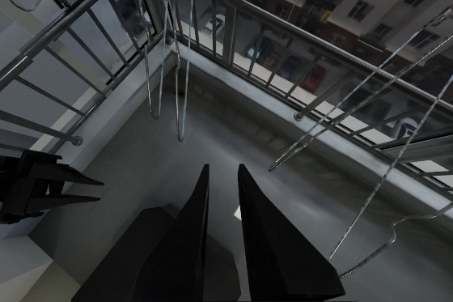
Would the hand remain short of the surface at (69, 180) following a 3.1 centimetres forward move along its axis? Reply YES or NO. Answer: YES
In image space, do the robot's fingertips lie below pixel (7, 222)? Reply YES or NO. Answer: NO
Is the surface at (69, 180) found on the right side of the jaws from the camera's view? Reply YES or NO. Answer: NO
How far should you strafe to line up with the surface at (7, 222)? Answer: left by 28.1 centimetres
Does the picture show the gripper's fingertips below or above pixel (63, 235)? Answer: above
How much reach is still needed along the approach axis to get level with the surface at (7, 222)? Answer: around 0.6 centimetres
